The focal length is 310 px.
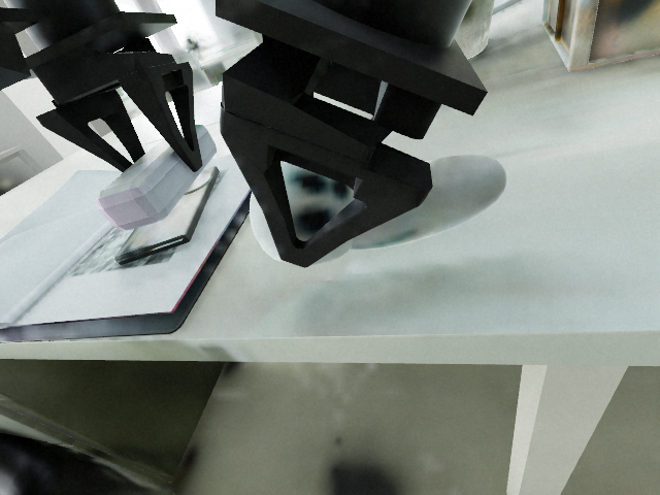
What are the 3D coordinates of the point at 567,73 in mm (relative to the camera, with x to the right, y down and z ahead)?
(246, -180, 323)

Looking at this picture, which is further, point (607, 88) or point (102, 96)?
point (607, 88)

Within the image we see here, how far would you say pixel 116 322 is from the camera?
239 mm

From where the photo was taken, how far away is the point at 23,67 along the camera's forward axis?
0.484 feet

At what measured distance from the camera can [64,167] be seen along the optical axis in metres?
0.905

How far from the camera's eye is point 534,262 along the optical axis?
164 mm

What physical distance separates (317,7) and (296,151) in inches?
1.46

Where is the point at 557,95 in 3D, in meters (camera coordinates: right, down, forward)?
(0.215, -0.144, 0.295)

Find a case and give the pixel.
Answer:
(137, 201)

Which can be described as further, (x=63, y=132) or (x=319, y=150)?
(x=63, y=132)

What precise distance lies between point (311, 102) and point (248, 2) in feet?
0.104

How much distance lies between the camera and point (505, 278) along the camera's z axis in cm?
16.2

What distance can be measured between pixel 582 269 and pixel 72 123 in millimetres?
321

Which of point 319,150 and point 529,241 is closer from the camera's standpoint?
point 319,150

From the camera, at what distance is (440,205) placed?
0.145m

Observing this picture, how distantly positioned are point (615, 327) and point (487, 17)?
0.485m

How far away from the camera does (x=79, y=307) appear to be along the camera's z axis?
10.53 inches

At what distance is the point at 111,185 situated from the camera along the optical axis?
0.699 ft
